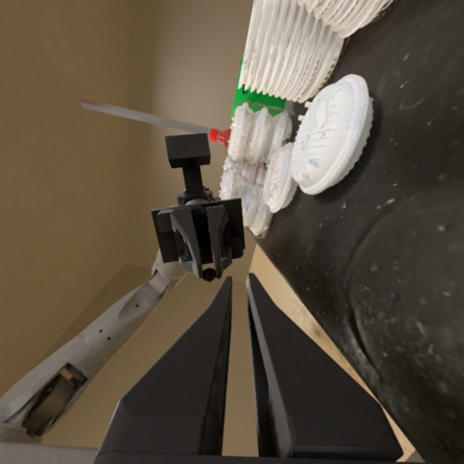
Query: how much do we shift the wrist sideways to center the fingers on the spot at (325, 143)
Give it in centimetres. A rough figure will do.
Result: 11 cm to the right
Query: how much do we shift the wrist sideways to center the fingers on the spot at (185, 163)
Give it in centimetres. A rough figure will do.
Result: 6 cm to the left
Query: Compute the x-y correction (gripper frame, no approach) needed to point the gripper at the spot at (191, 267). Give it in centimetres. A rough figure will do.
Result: 4 cm to the left, then 4 cm down
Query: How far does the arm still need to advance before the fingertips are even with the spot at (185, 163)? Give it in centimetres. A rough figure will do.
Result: about 14 cm
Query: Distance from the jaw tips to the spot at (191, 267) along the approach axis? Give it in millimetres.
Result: about 58 mm
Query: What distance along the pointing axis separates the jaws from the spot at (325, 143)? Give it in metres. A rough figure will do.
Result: about 0.20 m
